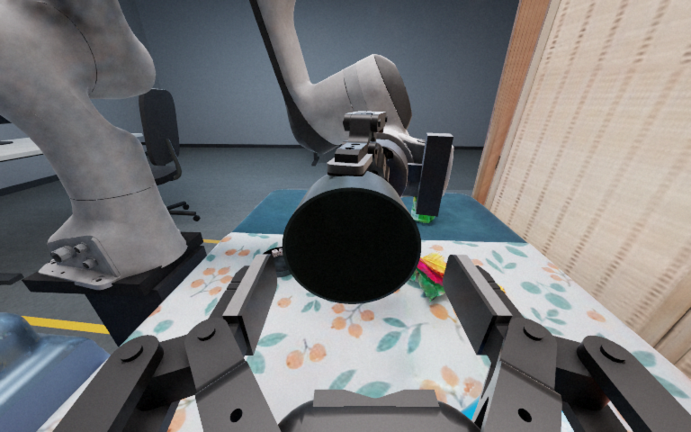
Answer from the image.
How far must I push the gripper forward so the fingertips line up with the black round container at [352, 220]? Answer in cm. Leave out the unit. 7
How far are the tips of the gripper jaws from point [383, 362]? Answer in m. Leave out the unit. 0.24
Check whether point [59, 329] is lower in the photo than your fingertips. yes
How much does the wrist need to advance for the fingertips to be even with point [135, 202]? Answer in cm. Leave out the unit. 26
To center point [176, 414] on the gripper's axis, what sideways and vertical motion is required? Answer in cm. left: 18, down: 22
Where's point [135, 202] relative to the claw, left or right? left
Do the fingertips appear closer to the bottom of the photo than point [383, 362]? no
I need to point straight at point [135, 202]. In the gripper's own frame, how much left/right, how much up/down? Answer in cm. left: 35, down: 8
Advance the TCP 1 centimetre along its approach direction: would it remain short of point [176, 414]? yes
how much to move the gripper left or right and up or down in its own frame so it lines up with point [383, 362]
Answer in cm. right: 4, down: 22
